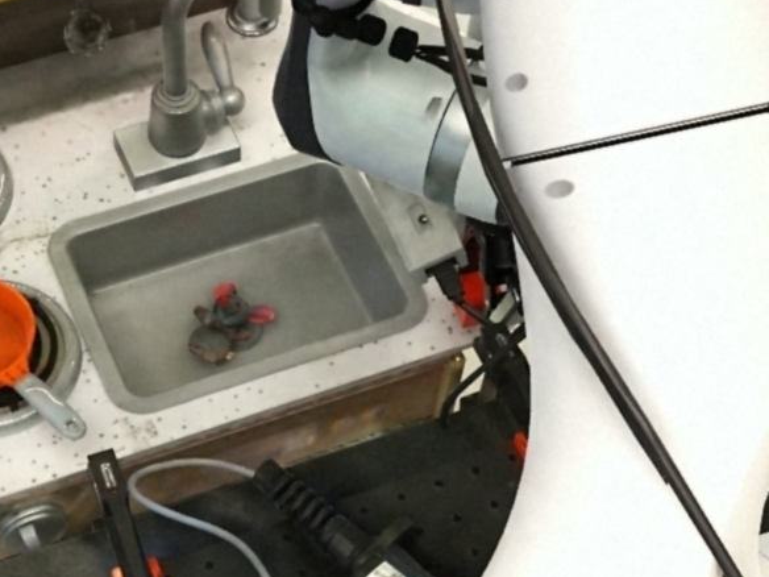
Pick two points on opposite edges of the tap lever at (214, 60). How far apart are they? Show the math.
Physical span ≈ 7.4 cm
Endpoints: (203, 23), (232, 115)
Apparent span = √((232 - 203)² + (115 - 23)²) = 96 px
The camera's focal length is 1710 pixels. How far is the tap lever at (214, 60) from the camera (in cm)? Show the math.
Distance = focal length × physical span / apparent span = 1710 × 7.4 / 96 = 131.8 cm
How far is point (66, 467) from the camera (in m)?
1.216
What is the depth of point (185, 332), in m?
1.363
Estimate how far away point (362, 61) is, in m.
0.973
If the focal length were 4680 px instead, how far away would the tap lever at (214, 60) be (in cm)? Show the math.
Distance = focal length × physical span / apparent span = 4680 × 7.4 / 96 = 360.8 cm
